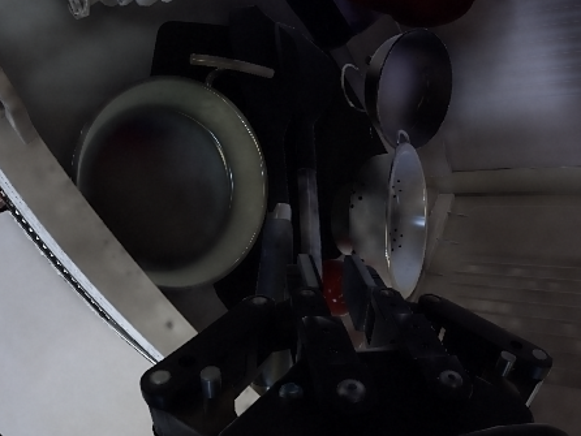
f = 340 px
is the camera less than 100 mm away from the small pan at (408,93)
no

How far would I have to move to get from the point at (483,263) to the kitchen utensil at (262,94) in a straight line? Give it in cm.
Best guess: 19.7 cm.

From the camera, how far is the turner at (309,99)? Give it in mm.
About 211 mm.

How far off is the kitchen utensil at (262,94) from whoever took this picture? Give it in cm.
About 18.0 cm from the camera.

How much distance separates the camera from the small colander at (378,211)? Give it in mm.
The depth is 183 mm.

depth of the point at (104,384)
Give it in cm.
Close to 35.9 cm.

